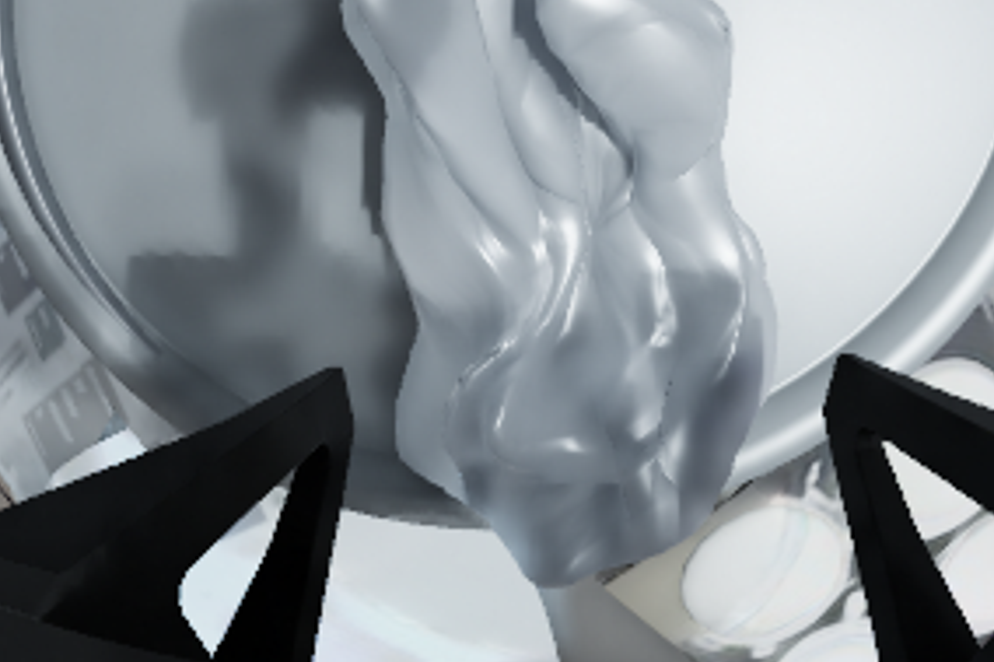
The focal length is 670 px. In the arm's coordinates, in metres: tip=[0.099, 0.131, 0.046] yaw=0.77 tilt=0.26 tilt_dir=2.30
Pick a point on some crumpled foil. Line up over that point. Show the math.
Crumpled foil: pixel (586, 138)
Where the gripper would land: (583, 344)
Error right in the picture ~ 0.001 m
Error up in the picture ~ 0.044 m
Picture right, in the arm's axes = (cos(yaw), sin(yaw)) = (cos(0.77), sin(0.77)) = (0.718, 0.696)
Picture up, in the arm's axes = (-sin(yaw), cos(yaw)) = (-0.696, 0.718)
Move = error right * picture right + error up * picture up = 0.001 * (0.718, 0.696) + 0.044 * (-0.696, 0.718) = (-0.030, 0.032) m
New position = tip + move = (0.099, 0.131) + (-0.030, 0.032) = (0.069, 0.163) m
Distance to move = sqrt((-0.030)**2 + 0.032**2) = 0.044 m
Already lined up (within 0.02 m)? 0.044 >= 0.02, so no
